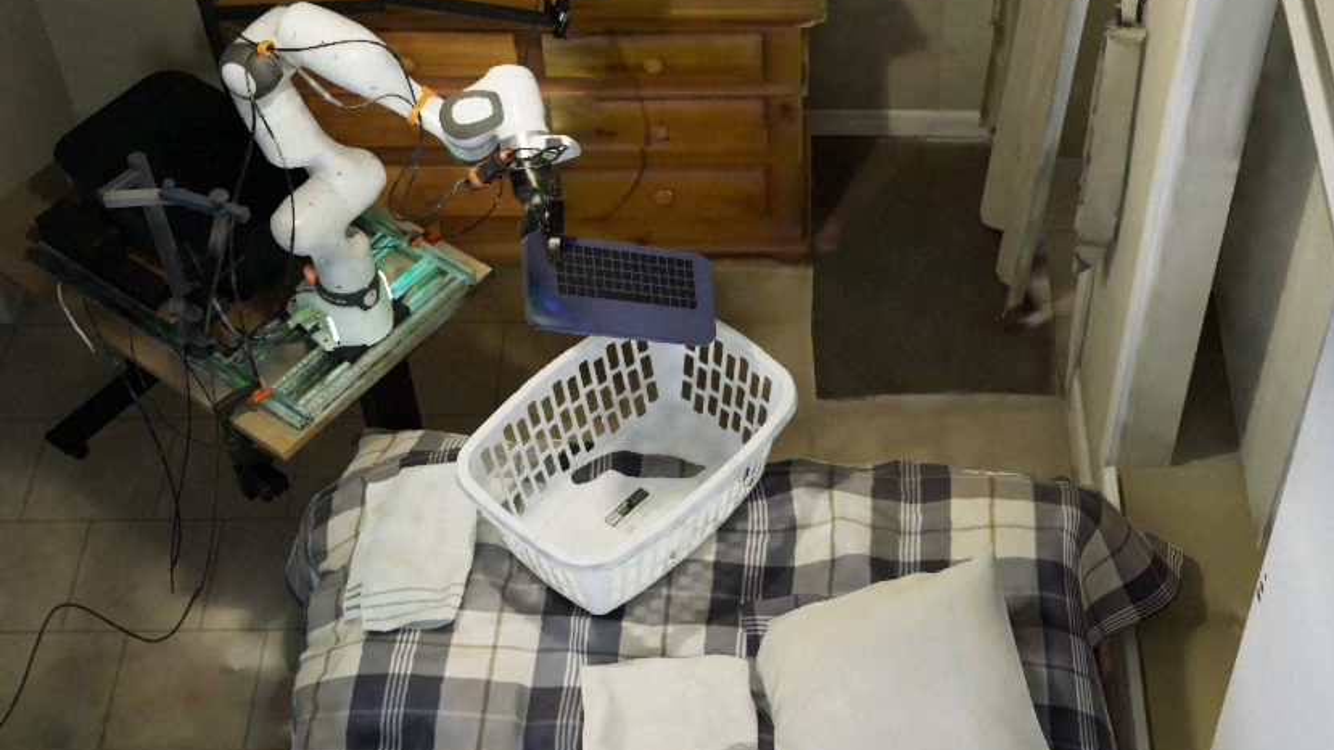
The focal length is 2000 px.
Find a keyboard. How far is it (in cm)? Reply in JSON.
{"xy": [671, 279], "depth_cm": 355.6}
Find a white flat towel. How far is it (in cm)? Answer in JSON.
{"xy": [662, 742], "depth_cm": 348.3}
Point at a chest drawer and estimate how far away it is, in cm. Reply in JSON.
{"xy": [732, 58], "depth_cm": 464.5}
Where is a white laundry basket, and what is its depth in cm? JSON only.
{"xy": [599, 520], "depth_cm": 379.3}
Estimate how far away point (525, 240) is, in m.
3.40
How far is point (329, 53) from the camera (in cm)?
341.8
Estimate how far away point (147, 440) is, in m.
4.80
